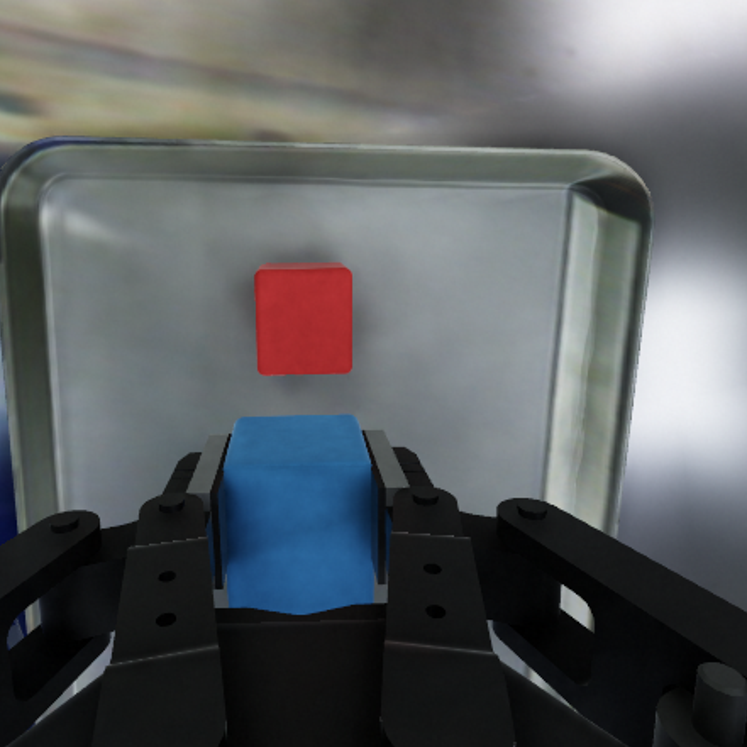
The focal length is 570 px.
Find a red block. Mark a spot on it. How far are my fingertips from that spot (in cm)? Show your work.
Where the fingertips would meet: at (298, 476), depth ~ 14.9 cm
Red block: at (297, 317), depth ~ 20.9 cm
Ahead = object depth - fingertip depth = 20.9 - 14.9 = 6.0 cm
Right of the fingertips ~ 0.0 cm
Down from the fingertips ~ -4.3 cm
Distance = sqrt(ahead**2 + right**2 + down**2) = sqrt(6.0**2 + 0.0**2 + (-4.3)**2) = 7.4 cm
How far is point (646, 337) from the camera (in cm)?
25.4
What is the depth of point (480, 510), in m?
0.27
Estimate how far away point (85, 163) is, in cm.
22.8
